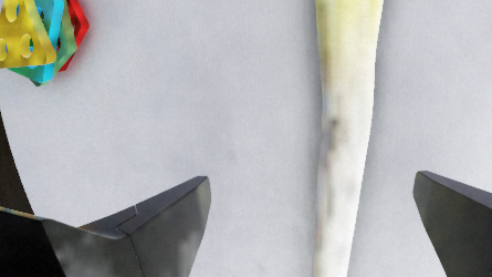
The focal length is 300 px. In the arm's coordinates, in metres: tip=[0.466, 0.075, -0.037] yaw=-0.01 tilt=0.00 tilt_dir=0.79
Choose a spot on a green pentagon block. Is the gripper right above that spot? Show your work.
Green pentagon block: at (67, 51)
Where the gripper would land: (307, 145)
Gap right in the image ≈ -0.120 m
Gap up in the image ≈ 0.057 m
Image right, in the arm's axes = (cos(yaw), sin(yaw)) = (cos(-0.01), sin(-0.01)) = (1.000, -0.010)
Image up, in the arm's axes = (-sin(yaw), cos(yaw)) = (0.010, 1.000)
Move = gap right × image right + gap up × image up = -0.120 × (1.000, -0.010) + 0.057 × (0.010, 1.000) = (-0.119, 0.058) m
Target = tip + move = (0.466, 0.075) + (-0.119, 0.058) = (0.347, 0.133) m
Length of the move = √((-0.119)² + 0.058²) = 0.132 m
Lined up (within 0.02 m)? 0.132 ≥ 0.02, so no
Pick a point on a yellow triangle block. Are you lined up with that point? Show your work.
Yellow triangle block: at (27, 21)
Where the gripper would land: (307, 145)
Gap right in the image ≈ -0.131 m
Gap up in the image ≈ 0.074 m
Image right, in the arm's axes = (cos(yaw), sin(yaw)) = (cos(-0.01), sin(-0.01)) = (1.000, -0.010)
Image up, in the arm's axes = (-sin(yaw), cos(yaw)) = (0.010, 1.000)
Move = gap right × image right + gap up × image up = -0.131 × (1.000, -0.010) + 0.074 × (0.010, 1.000) = (-0.130, 0.075) m
Target = tip + move = (0.466, 0.075) + (-0.130, 0.075) = (0.336, 0.150) m
Length of the move = √((-0.130)² + 0.075²) = 0.150 m
Lined up (within 0.02 m)? 0.150 ≥ 0.02, so no
